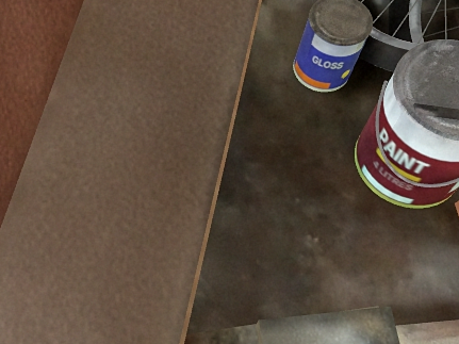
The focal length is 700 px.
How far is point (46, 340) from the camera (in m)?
0.16
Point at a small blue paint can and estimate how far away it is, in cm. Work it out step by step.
Location: (314, 71)
Edge pixels: (298, 49), (353, 69)
Size in the image = √((353 − 298)² + (69 − 49)²) = 59 px
Actual size ≈ 9.2 cm
Distance = focal length × actual size / size in the image = 700 × 9.2 / 59 = 109.2 cm
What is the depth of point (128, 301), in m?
0.17
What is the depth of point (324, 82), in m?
1.12
